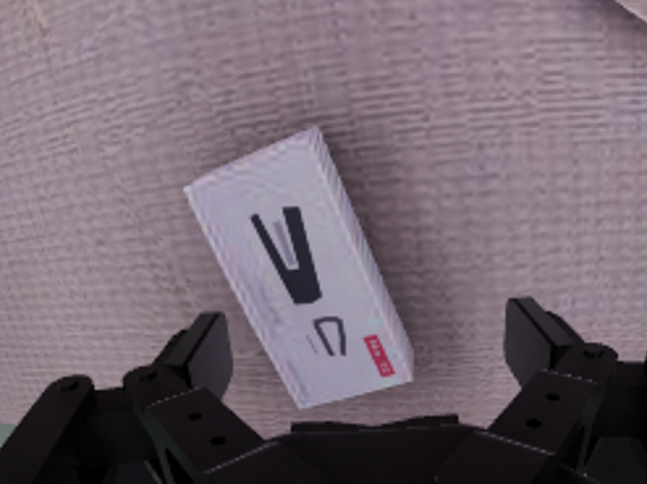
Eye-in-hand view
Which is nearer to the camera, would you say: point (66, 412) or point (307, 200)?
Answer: Point (66, 412).
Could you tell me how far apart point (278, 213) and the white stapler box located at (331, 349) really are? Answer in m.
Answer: 0.070 m.
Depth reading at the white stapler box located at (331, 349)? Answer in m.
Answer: 0.232 m.
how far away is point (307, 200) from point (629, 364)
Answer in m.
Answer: 0.141 m.
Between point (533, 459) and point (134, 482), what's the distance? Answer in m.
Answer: 0.400 m.
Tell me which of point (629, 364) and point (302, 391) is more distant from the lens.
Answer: Point (302, 391).
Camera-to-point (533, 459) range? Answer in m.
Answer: 0.058 m.
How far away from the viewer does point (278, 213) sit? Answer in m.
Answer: 0.211 m.
